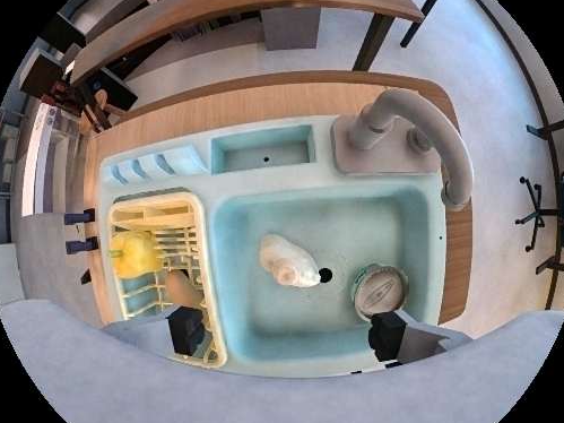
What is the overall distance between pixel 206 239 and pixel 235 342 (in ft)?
0.378

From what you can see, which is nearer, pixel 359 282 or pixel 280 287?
pixel 359 282

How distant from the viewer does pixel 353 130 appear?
0.144m

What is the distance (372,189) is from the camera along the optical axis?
0.616ft

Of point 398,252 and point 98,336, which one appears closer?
point 98,336

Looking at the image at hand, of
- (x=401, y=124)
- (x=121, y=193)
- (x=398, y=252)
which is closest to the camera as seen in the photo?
(x=401, y=124)

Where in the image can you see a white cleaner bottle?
(280, 259)

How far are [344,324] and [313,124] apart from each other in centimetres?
22.7

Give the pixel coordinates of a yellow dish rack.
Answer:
(153, 208)

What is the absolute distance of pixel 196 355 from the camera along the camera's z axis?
0.583ft

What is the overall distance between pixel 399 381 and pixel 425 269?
195 millimetres

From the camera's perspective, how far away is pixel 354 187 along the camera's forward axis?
17.8 cm

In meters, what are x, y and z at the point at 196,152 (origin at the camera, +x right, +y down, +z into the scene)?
(-0.080, -0.055, 0.178)

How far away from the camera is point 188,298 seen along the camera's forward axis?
0.197 metres

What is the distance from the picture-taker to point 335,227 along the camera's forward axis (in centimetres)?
22.6

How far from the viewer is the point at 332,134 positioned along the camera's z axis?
6.44 inches

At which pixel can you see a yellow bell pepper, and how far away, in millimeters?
(133, 245), 161 millimeters

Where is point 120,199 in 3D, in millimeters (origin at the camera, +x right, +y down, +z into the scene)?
(-187, -14, 189)

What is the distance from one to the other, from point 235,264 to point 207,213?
70 millimetres

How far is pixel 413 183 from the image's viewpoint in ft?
0.557

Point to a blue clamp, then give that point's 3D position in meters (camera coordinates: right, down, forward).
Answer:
[78,248], at (-0.360, 0.064, 0.238)
